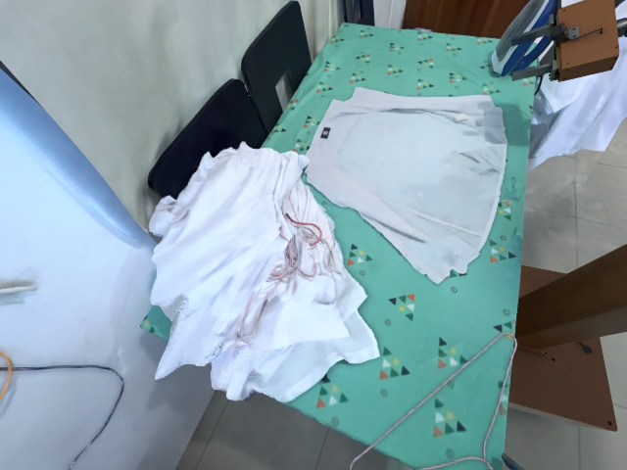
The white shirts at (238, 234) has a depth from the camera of 22.1 inches.
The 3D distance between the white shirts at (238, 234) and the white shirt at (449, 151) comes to 26.4 inches.
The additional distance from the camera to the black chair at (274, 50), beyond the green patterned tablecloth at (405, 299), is 10.2 inches.
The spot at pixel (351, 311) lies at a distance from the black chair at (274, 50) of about 33.2 inches.
